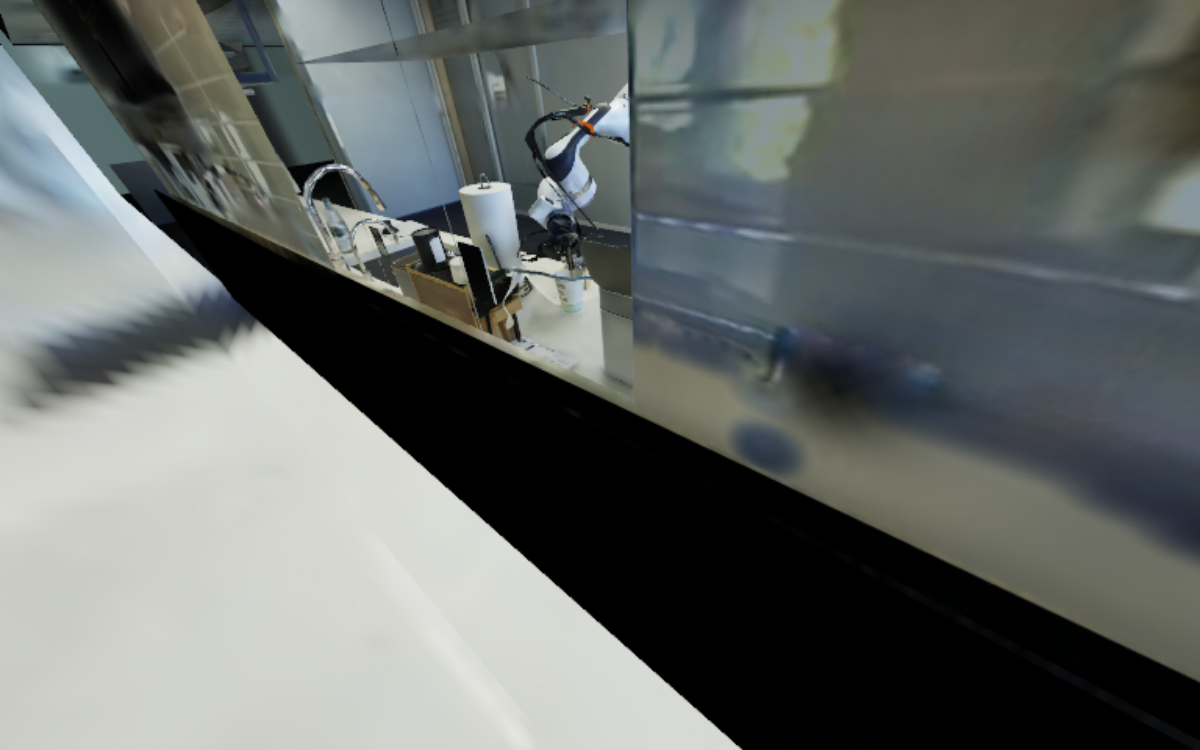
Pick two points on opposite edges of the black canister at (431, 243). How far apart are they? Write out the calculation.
True size: about 11.2 cm
Edges: (430, 226), (435, 271)
Apparent size = sqrt((435 - 430)^2 + (271 - 226)^2) = 45 px
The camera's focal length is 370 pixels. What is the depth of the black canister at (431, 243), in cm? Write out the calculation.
Distance = focal length * true size / apparent size = 370 * 11.2 / 45 = 92.1 cm
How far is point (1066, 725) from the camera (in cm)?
34.5
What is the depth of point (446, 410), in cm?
106.7
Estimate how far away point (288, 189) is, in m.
1.143
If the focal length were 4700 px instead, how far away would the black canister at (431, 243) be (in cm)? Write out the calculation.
Distance = focal length * true size / apparent size = 4700 * 11.2 / 45 = 1169.8 cm
